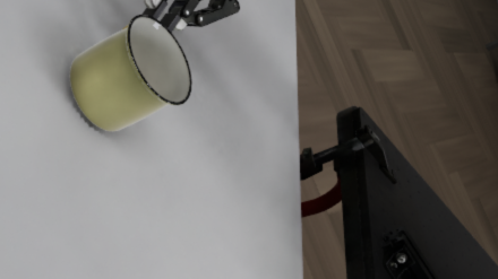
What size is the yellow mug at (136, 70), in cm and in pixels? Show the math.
True size ~ 12.2 cm
Opposite edges: (76, 101), (182, 48)
Size in the image = sqrt((182 - 76)**2 + (101 - 48)**2) = 119 px
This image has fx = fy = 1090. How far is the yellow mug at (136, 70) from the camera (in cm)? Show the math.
Depth = focal length * true size / size in the image = 1090 * 12.2 / 119 = 111.7 cm
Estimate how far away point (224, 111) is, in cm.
132.8
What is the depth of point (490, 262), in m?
1.69
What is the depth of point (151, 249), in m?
1.05
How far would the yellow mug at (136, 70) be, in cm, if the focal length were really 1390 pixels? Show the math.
Depth = focal length * true size / size in the image = 1390 * 12.2 / 119 = 142.5 cm
